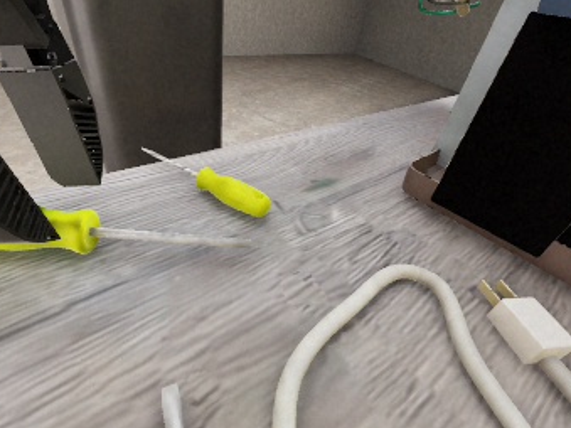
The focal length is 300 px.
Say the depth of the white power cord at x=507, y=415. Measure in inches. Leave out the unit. 5.0
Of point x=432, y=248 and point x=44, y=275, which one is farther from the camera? point x=432, y=248
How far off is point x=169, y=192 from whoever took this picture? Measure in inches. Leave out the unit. 8.9
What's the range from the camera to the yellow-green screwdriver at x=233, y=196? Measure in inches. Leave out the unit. 8.2
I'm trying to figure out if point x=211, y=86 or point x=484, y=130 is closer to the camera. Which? point x=484, y=130
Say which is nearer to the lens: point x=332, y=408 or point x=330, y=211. point x=332, y=408
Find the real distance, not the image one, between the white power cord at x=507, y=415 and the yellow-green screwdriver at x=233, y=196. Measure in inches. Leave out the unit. 6.9
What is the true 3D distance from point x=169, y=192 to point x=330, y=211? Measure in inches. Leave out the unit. 4.9
